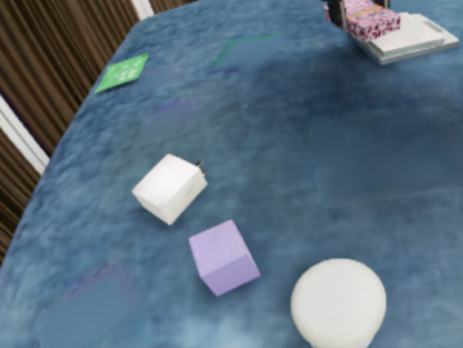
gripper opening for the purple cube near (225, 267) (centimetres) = 3.7
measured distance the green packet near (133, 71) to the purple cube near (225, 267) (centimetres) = 46.4
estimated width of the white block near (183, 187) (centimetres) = 5.9
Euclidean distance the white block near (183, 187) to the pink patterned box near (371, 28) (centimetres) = 26.9
